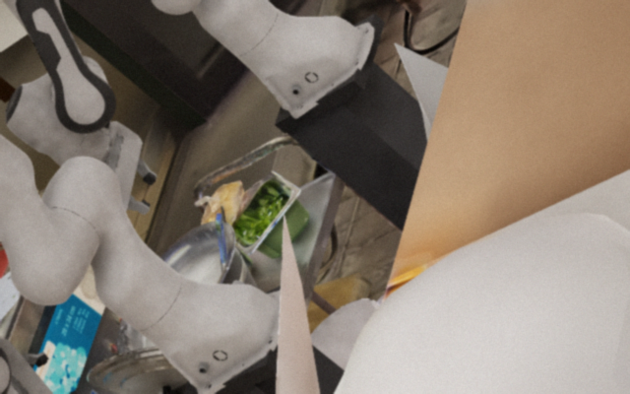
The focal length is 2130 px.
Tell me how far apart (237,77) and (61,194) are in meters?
2.288

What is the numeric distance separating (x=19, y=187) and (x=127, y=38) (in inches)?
87.96

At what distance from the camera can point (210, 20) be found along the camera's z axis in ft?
12.049

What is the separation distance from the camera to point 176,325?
10.794 feet

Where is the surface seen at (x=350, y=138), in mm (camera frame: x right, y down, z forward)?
(64, -104, 3774)

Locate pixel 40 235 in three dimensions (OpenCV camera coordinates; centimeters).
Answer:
(-40.7, 5.8, 316.3)

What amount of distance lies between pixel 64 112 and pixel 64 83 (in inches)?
1.95

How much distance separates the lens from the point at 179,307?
3.290 metres

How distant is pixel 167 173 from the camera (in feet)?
18.141

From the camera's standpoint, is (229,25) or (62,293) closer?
(62,293)

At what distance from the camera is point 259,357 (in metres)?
3.267

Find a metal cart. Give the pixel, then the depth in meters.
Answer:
[260,150], 4.026 meters

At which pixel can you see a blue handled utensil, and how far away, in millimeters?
(221, 247), 3732 millimeters

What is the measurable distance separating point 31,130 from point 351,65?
559mm

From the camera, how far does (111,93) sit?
352.4 centimetres

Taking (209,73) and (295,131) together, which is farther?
(209,73)

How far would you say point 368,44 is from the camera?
3689 millimetres

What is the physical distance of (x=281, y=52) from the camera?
3.688m
